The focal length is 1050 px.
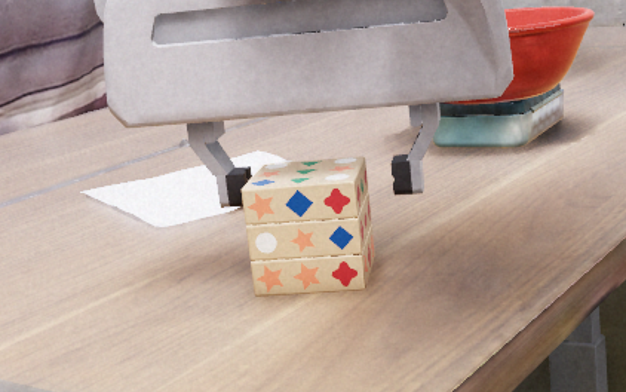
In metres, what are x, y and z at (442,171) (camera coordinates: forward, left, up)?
(0.748, -0.093, 0.017)

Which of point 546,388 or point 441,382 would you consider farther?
point 546,388

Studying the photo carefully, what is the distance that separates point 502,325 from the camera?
452 mm

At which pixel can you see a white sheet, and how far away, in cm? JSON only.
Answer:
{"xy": [156, 193], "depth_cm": 76.4}

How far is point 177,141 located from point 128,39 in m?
0.47

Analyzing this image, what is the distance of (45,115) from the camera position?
1181 mm

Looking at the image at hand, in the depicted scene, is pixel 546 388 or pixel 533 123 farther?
pixel 546 388

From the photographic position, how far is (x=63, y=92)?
119.5 centimetres

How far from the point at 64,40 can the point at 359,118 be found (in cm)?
38.4

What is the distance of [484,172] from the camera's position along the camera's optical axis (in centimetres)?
73.0

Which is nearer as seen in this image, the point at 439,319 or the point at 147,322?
the point at 439,319

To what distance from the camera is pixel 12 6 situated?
1.12 m

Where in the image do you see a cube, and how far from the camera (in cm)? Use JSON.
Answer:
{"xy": [325, 250], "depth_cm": 51.4}

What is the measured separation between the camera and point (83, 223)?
71.6cm

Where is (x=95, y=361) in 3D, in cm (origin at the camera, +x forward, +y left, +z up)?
(46.7, 9.5, -7.3)

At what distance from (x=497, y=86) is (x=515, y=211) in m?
0.15

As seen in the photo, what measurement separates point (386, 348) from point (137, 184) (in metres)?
0.40

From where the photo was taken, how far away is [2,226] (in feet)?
2.41

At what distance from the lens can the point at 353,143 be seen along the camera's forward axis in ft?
2.90
